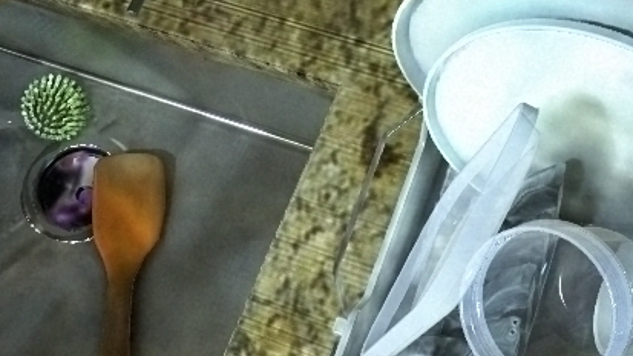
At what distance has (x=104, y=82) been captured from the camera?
1.177m

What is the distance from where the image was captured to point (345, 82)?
964 millimetres

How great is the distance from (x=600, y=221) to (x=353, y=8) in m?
0.296

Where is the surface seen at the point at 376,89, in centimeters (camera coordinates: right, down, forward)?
(5.0, -7.4, 95.7)

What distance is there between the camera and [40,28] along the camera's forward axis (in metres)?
1.116

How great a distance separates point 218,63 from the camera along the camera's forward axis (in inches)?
40.03

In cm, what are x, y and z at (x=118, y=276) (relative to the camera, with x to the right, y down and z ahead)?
(-18.8, 9.4, 108.5)

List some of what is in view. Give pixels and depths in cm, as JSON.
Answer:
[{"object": "wooden spatula", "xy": [117, 224], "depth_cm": 110.8}, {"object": "green scrub brush", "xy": [52, 111], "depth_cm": 116.1}, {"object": "short clear cup", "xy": [606, 272], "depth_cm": 63.2}]

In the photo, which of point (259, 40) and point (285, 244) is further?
point (259, 40)

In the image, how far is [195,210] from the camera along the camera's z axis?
3.650 ft

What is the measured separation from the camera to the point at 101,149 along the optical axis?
1156mm

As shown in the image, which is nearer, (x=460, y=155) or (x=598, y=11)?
(x=598, y=11)

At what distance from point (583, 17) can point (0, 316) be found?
2.167 ft

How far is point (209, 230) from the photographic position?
1102 millimetres

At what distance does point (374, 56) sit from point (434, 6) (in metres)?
0.230

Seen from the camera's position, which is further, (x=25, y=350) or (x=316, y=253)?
(x=25, y=350)

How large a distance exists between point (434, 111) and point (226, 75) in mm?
287

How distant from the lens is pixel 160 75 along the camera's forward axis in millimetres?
1106
